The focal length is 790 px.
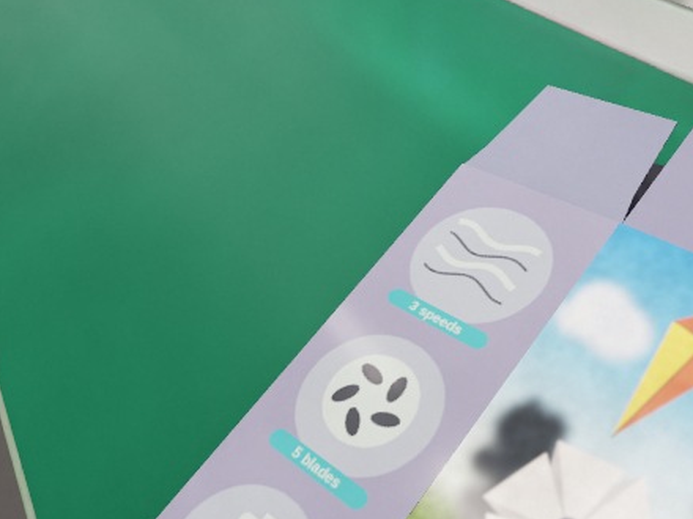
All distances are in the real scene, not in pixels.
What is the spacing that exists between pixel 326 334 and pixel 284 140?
20.3cm

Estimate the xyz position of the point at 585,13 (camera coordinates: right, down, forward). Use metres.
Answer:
(0.127, -0.131, 0.407)

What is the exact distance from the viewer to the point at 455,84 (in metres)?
0.412

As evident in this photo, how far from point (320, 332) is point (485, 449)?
6.9cm

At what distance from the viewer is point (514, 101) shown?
15.18 inches

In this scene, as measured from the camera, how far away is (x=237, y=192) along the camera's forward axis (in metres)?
0.423

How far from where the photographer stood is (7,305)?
436 mm

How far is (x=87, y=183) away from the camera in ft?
1.591

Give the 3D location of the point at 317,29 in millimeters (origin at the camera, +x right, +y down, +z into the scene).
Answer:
(-18, -148, 501)

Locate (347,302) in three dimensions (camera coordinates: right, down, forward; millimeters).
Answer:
(1, 14, 263)

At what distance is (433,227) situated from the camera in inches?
10.63

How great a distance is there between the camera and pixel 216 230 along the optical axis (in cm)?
40.9

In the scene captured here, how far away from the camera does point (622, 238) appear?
0.792ft

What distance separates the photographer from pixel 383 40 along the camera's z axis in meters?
0.465

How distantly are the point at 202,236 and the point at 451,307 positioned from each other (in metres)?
0.197
